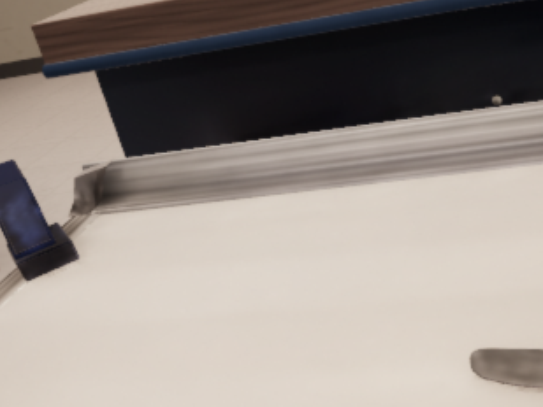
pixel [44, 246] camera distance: 39.1 cm
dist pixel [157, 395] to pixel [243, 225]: 12.5 cm
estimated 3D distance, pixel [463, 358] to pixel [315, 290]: 7.9 cm
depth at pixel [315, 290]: 30.8 cm
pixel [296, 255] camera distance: 34.0 cm
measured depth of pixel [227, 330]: 29.9 cm
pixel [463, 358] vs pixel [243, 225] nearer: pixel [463, 358]
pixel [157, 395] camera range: 27.3 cm
